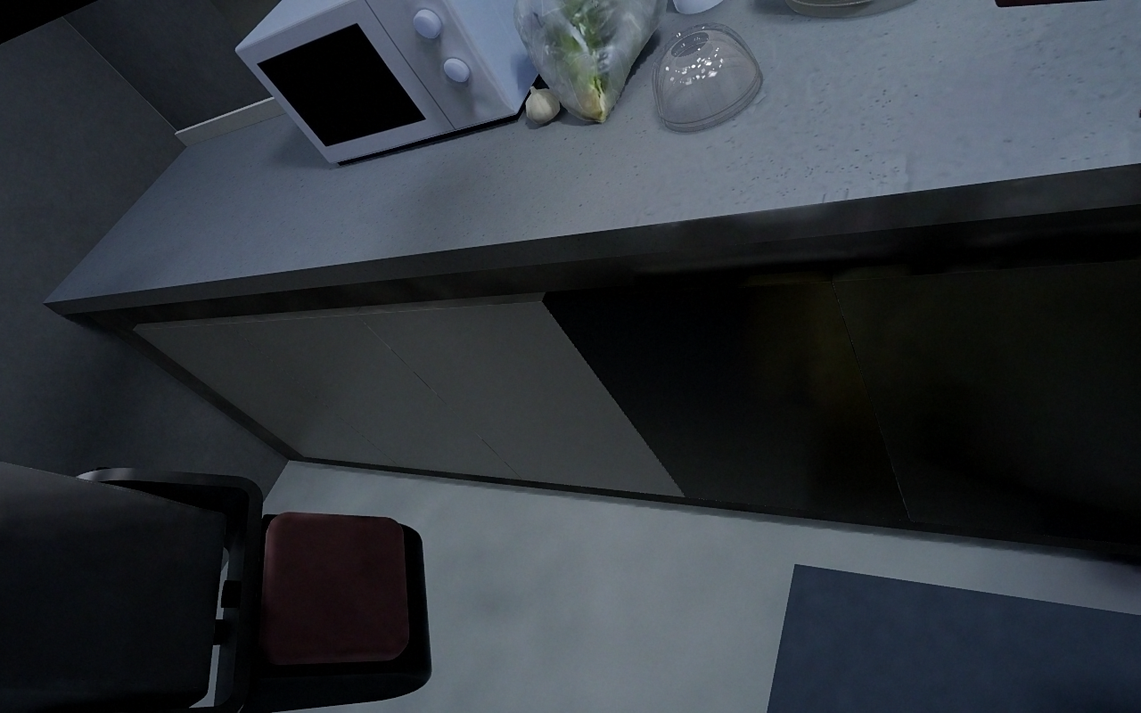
Width of the clear glass bowl near (701,83) please. Use a full sentence.
Answer:
The span of the clear glass bowl near (701,83) from edge to edge is 11.9 centimeters.
